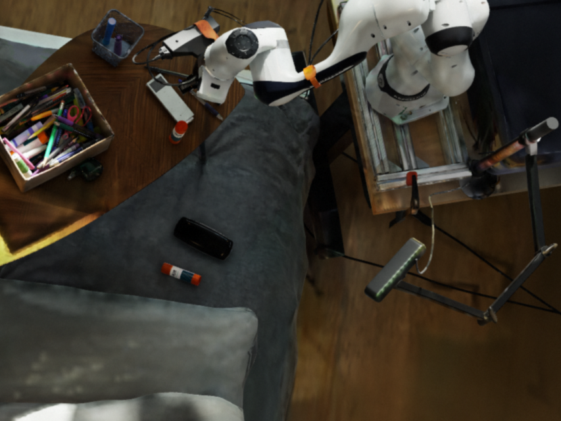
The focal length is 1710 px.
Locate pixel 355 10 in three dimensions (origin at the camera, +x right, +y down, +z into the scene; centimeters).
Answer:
(16.1, -42.9, 366.5)

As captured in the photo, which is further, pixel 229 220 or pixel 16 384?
pixel 229 220

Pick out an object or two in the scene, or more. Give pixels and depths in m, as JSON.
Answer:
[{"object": "white remote", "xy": [165, 91], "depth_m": 4.050}, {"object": "cardboard box", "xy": [68, 72], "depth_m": 3.954}, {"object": "mesh pen holder", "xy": [113, 58], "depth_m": 4.001}]

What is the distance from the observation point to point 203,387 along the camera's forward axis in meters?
4.23

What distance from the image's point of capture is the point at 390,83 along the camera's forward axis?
4231 millimetres

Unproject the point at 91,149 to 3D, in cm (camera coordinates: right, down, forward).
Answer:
(-43.6, -14.0, 393.0)

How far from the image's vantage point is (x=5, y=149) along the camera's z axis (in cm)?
383.8

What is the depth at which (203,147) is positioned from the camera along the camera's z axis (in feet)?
14.63

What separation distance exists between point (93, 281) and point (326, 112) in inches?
32.13

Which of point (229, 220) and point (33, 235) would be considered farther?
point (229, 220)

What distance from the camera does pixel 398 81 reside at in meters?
4.18

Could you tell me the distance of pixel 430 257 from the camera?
3.92m

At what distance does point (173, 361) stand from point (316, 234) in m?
0.89

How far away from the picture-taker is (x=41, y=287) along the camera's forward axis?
13.824 ft

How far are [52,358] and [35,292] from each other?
0.565 feet

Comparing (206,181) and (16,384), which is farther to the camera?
(206,181)

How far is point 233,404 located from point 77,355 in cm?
39.9

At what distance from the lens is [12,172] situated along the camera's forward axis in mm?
3907
